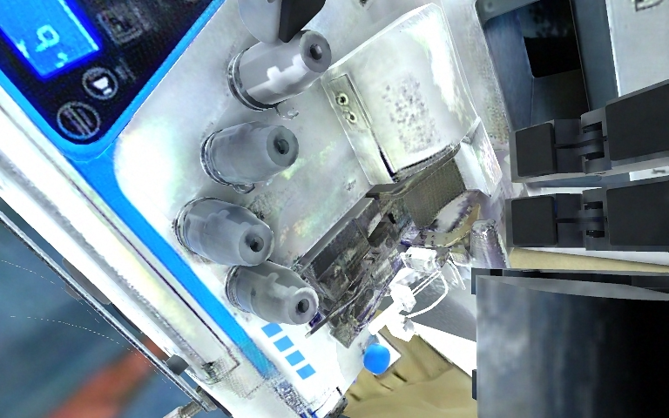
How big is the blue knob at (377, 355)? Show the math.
Real size ≈ 1.6 cm
Endpoints: (370, 371), (383, 345)
Size in pixels = √((383 - 370)² + (371 - 345)²) = 29 px
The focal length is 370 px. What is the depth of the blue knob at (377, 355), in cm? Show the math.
Distance = focal length × real size / size in pixels = 370 × 1.6 / 29 = 20.4 cm
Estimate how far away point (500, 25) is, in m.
0.23
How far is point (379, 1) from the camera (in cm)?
20.4
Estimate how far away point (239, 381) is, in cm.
17.5
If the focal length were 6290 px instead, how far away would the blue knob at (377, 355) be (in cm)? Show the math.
Distance = focal length × real size / size in pixels = 6290 × 1.6 / 29 = 347.0 cm
